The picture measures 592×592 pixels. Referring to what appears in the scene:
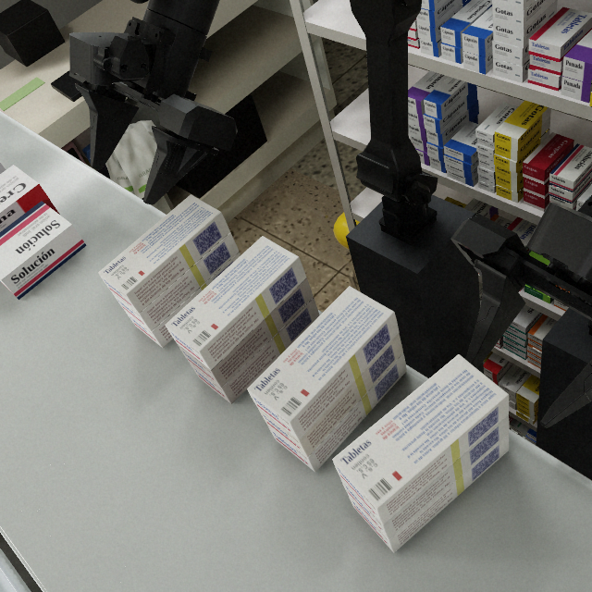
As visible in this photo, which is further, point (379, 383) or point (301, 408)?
point (379, 383)

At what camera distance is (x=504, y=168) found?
143.1 cm

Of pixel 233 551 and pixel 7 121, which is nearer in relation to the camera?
pixel 233 551

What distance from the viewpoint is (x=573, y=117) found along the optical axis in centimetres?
160.4

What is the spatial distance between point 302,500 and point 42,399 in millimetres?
263

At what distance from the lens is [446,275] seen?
1.064 metres

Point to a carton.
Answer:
(487, 446)

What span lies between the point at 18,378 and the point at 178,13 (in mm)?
355

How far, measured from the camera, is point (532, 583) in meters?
0.427

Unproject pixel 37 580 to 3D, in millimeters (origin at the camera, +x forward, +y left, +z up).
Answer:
(507, 189, -208)

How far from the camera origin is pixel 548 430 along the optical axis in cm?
104.4

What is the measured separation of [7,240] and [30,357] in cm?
14.0

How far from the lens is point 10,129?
909mm

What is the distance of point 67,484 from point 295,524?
193 mm

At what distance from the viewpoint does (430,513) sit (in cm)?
45.7

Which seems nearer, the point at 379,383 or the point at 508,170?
the point at 379,383

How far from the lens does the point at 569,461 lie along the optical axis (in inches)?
41.90

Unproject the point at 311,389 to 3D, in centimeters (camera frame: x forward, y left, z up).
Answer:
(45.9, -1.0, -6.2)
